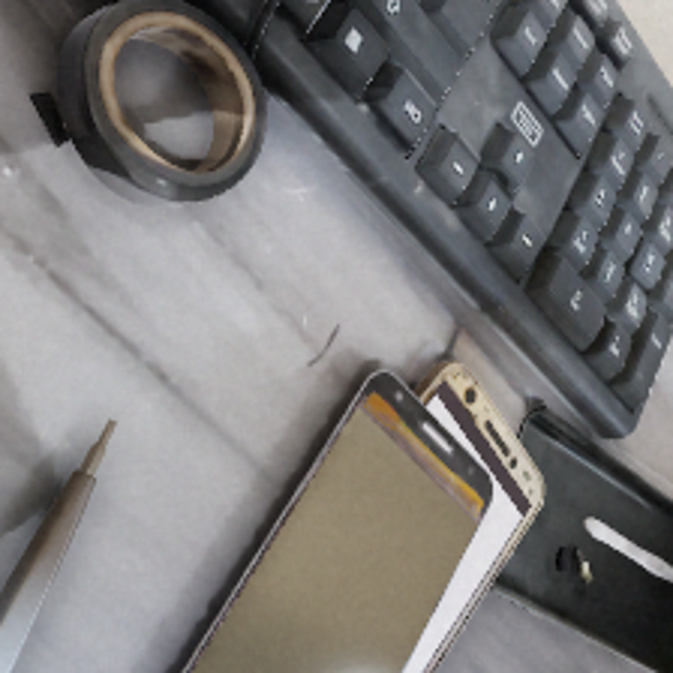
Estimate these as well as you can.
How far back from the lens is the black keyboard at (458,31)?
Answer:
Close to 0.307 m.
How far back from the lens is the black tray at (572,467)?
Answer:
Close to 0.378 m.
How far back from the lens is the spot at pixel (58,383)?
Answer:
Close to 0.259 m.
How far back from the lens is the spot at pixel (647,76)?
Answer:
Close to 0.380 m.
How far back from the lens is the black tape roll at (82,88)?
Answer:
Close to 0.247 m.
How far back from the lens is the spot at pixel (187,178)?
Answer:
Close to 0.263 m.
